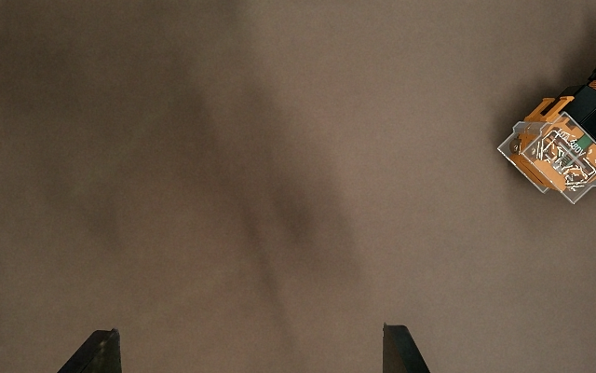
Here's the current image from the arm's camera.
Prompt: Camera distance of the point at [263, 269]?
Response: around 21.8 cm

Prompt: I need to know: is the point at [16, 338] over 40 cm from the camera? Reply YES or NO.
Response: NO

Prompt: Distance of the point at [513, 267] from the lens?
Response: around 21.6 cm

Prompt: Distance of the point at [508, 121] from the lens?
Response: around 21.1 cm

